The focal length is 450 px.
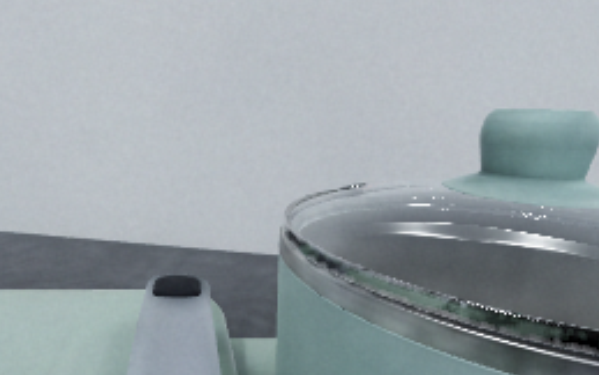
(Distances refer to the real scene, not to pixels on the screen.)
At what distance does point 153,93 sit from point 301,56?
0.602ft

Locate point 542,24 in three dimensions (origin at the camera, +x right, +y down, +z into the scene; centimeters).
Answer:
(22.5, -16.4, 54.1)

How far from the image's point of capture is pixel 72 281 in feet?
1.39

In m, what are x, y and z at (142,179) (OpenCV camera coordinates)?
(-0.216, -0.009, 0.558)

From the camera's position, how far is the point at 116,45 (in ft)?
1.72

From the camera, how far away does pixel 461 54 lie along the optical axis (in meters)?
0.54

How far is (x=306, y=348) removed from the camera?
0.14 m

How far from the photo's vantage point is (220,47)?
1.744ft

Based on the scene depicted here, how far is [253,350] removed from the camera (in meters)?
0.24

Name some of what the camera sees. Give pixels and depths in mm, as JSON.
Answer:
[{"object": "glass pot lid", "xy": [466, 230], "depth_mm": 135}]

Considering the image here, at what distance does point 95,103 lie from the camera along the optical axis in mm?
537

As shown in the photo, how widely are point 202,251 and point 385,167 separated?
23.9 cm

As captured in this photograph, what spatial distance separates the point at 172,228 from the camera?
0.57 meters

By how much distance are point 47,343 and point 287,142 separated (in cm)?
41.5

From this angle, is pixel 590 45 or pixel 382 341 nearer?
pixel 382 341

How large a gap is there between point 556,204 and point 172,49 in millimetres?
477

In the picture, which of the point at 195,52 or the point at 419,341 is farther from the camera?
the point at 195,52

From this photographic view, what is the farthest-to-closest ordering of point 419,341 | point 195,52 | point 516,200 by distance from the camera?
point 195,52
point 516,200
point 419,341
